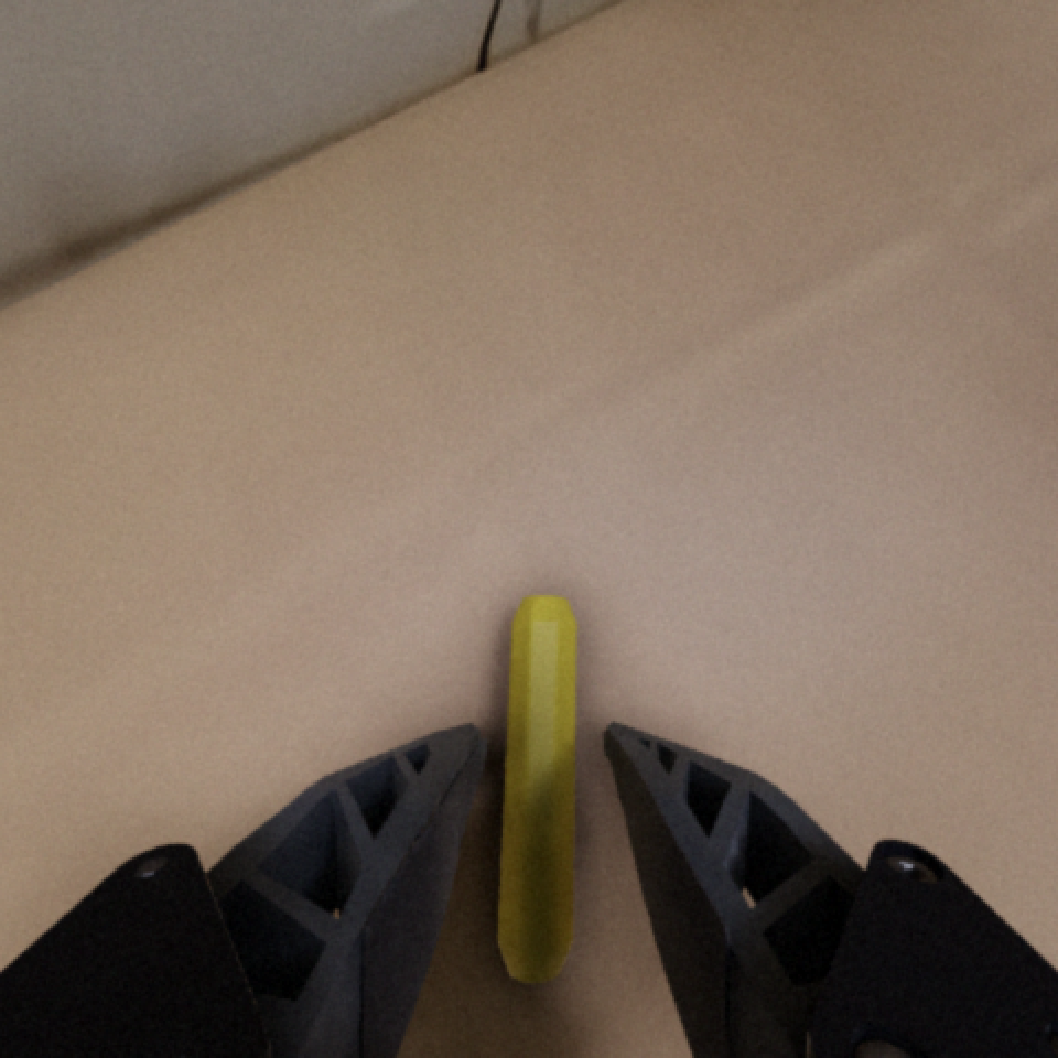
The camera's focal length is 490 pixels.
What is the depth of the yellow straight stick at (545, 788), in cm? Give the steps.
Physical size: about 1.7 cm
Edge pixels: (505, 788), (575, 789)
Apparent size = sqrt((575 - 505)^2 + (789 - 788)^2) = 70 px
Depth = focal length * physical size / apparent size = 490 * 1.7 / 70 = 11.9 cm
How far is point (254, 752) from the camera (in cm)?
12.9
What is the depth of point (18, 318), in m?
0.16
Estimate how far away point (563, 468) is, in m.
0.15
